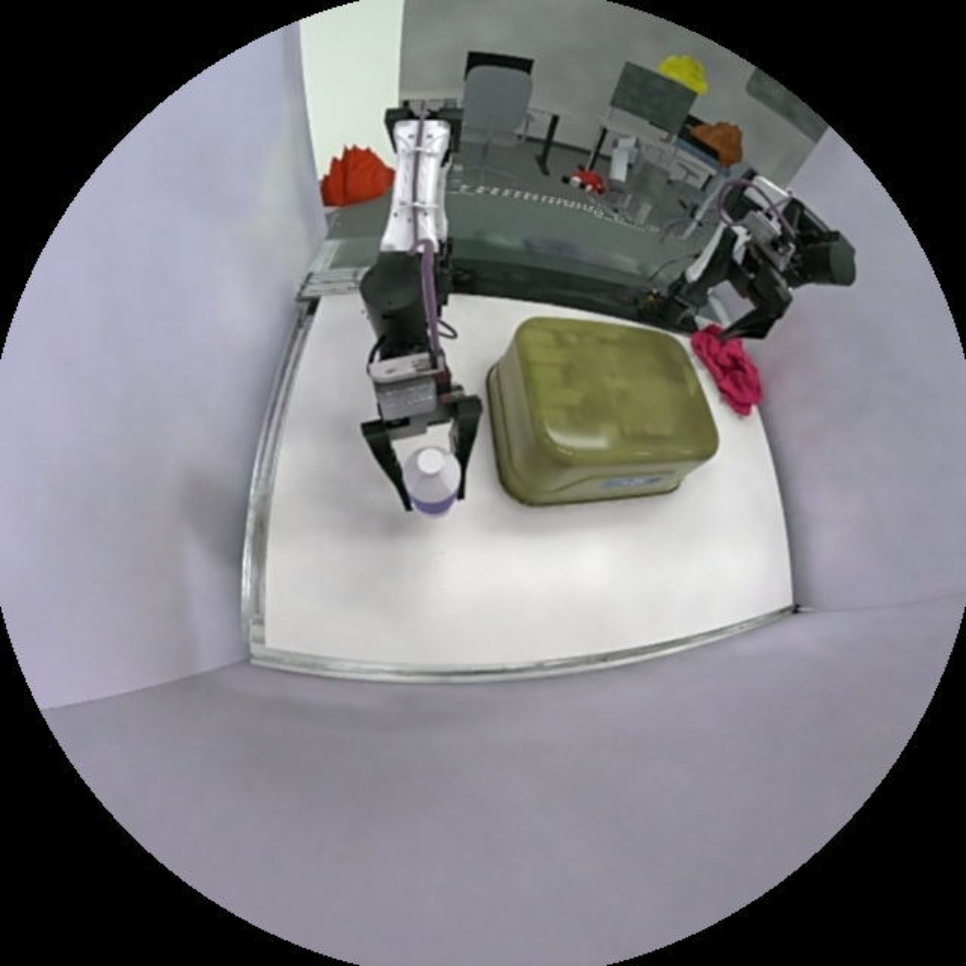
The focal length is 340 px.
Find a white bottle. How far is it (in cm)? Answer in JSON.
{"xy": [436, 483], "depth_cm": 27.5}
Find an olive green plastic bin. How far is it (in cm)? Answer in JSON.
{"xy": [654, 411], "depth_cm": 45.2}
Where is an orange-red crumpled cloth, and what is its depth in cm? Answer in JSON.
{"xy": [352, 171], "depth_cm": 66.8}
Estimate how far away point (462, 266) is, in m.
0.690
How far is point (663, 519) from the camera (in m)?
0.575
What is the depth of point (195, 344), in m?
0.325
